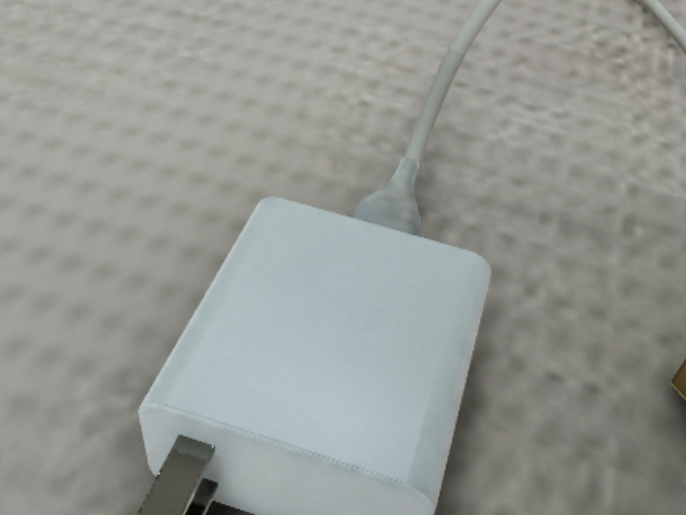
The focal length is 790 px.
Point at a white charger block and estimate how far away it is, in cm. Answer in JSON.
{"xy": [253, 405], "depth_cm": 12.4}
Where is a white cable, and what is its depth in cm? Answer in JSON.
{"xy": [440, 91], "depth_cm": 19.2}
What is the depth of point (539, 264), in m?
0.191
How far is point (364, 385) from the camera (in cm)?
12.9
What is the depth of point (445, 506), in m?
0.145
